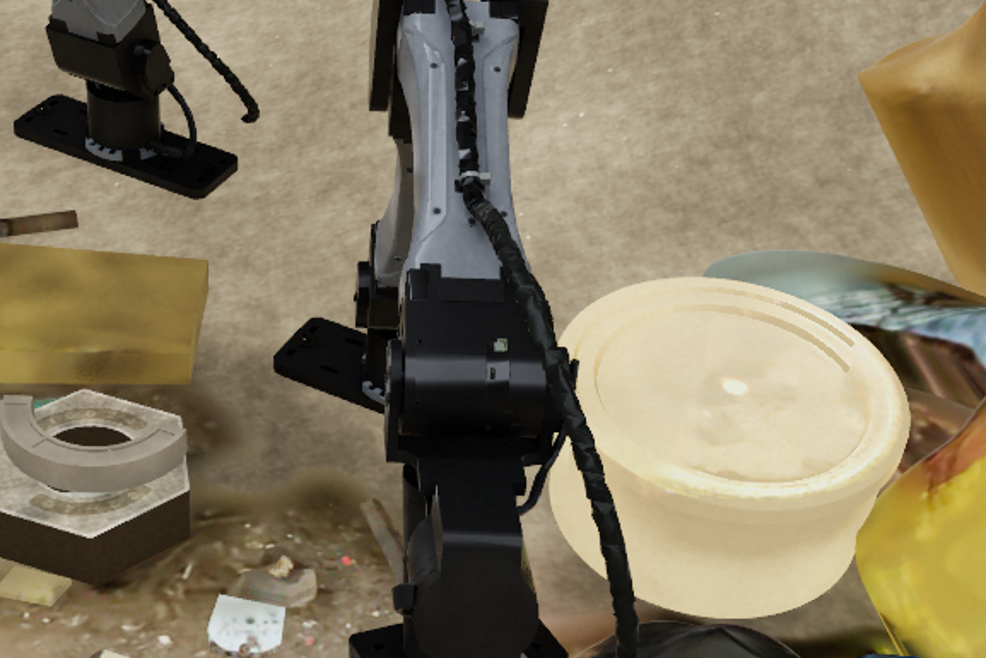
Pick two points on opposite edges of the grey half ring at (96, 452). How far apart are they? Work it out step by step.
Physical size ≈ 11.5 cm
Opposite edges: (1, 435), (175, 467)
Size in the image = √((175 - 1)² + (467 - 435)²) = 177 px
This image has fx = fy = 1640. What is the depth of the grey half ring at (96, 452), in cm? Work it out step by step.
Distance from the camera = focal length × physical size / size in the image = 1640 × 11.5 / 177 = 106.6 cm
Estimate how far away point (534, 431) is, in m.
0.78
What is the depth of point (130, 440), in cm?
113.4
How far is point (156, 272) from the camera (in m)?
1.31
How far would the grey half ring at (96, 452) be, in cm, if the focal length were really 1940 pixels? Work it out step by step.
Distance from the camera = focal length × physical size / size in the image = 1940 × 11.5 / 177 = 126.0 cm
